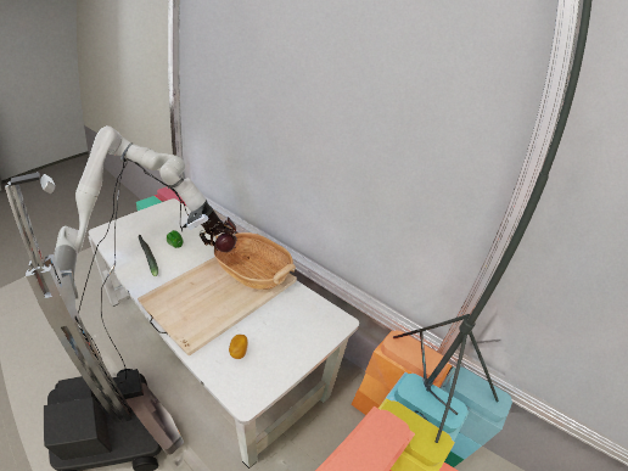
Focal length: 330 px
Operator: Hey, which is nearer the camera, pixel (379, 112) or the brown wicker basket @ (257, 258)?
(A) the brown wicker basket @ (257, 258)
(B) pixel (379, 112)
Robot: B
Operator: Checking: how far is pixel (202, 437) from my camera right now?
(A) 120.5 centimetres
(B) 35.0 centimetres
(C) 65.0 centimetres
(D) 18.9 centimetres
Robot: A
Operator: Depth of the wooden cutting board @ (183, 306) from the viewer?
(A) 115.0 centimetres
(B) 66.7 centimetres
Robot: A
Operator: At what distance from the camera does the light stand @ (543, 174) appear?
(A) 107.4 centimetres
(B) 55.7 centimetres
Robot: B
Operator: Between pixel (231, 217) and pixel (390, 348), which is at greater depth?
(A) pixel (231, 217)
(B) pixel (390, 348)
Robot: A
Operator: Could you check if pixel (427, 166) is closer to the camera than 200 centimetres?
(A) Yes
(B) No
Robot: A
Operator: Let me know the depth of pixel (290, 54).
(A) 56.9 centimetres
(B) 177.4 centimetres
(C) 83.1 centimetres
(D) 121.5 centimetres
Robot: D
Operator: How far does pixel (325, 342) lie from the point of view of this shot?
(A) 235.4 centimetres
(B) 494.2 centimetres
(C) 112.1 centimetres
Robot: C
